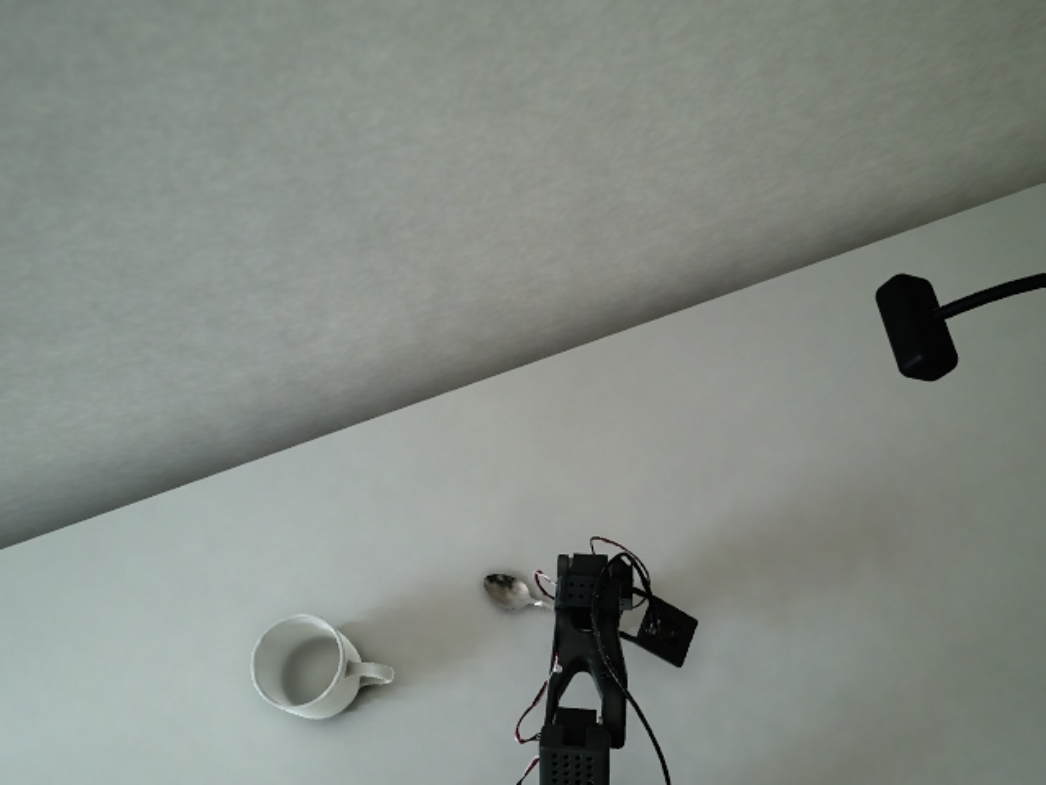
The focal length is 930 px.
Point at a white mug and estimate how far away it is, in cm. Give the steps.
Position in the image: (306, 687)
Edge pixels: (261, 635), (351, 700)
Size in pixels = sqrt((351 - 261)^2 + (700 - 635)^2) = 111 px
True size ≈ 11.0 cm
Distance from the camera = focal length * true size / size in pixels = 930 * 11.0 / 111 = 92.2 cm
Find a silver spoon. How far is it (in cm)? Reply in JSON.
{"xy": [517, 597], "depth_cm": 93.5}
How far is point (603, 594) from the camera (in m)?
0.739
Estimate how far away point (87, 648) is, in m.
0.945
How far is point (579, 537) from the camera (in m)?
0.961
